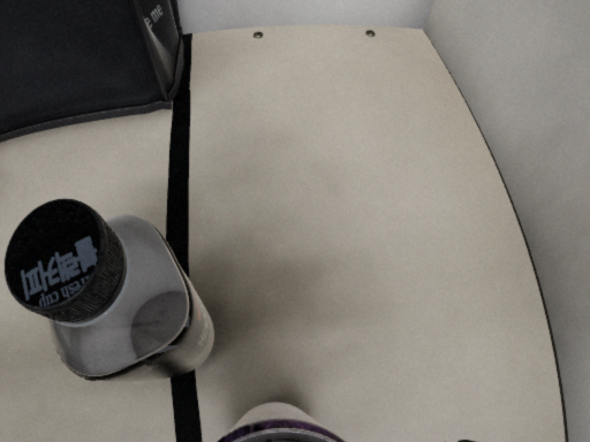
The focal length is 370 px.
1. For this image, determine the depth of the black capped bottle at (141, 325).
12.1 cm
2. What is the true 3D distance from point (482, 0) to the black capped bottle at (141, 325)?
40.6 cm
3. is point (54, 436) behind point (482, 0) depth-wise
no
